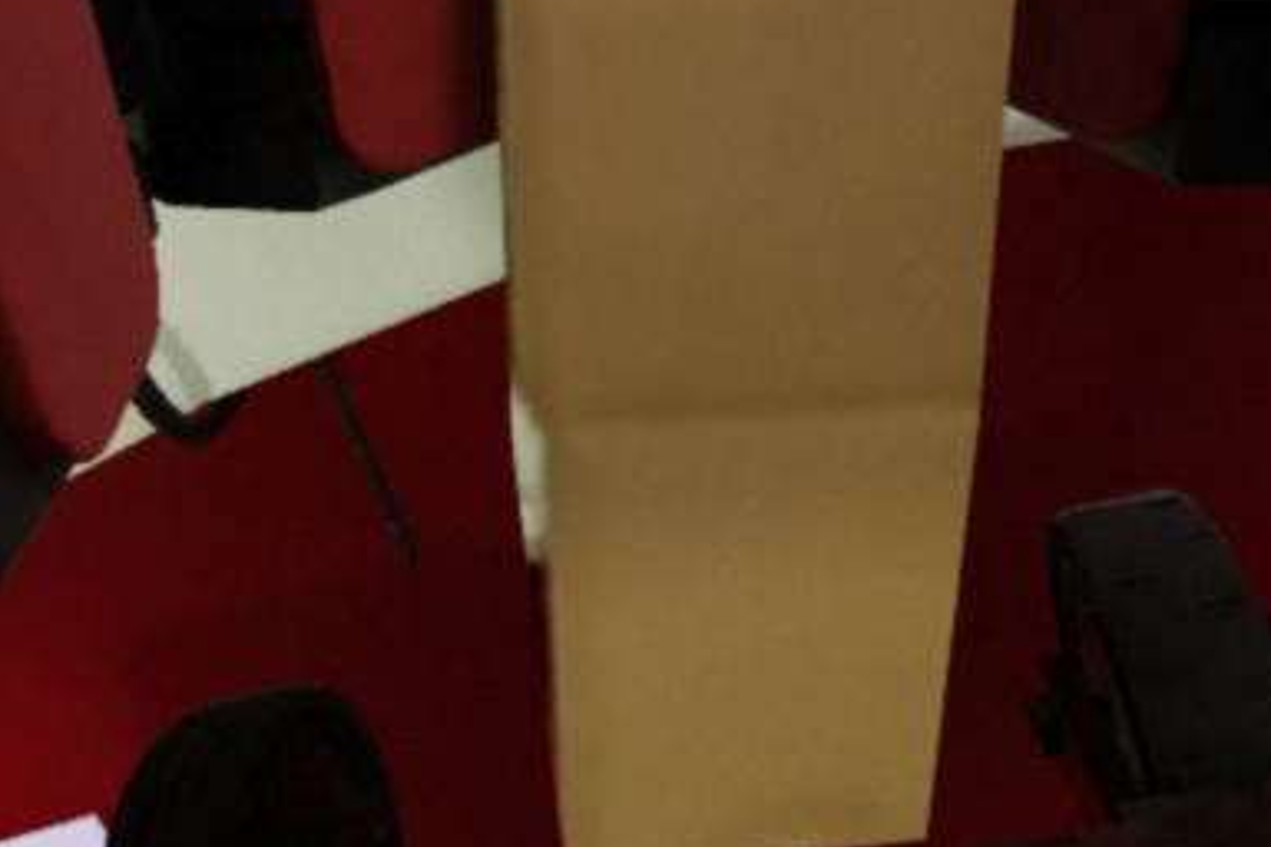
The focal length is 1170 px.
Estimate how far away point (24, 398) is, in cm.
7.2
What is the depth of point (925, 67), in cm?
13.1
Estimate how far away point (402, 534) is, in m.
0.462
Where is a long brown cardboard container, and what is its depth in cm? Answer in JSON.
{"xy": [779, 345], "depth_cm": 13.8}
